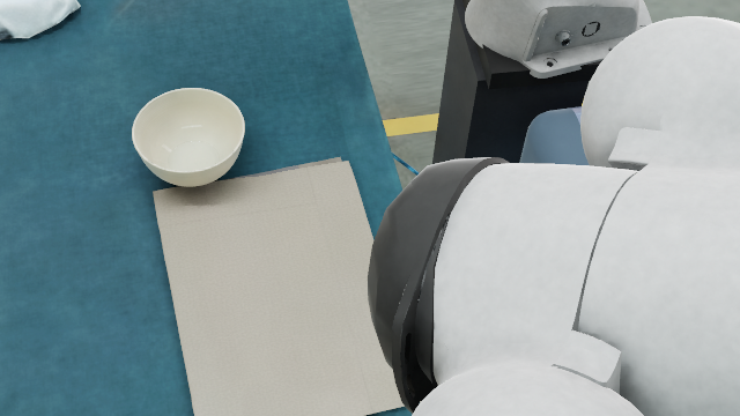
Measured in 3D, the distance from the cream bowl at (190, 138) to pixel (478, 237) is 77.9 cm.
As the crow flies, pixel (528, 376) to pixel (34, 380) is 72.9 cm.
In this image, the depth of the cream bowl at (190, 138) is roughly 114.3 cm.
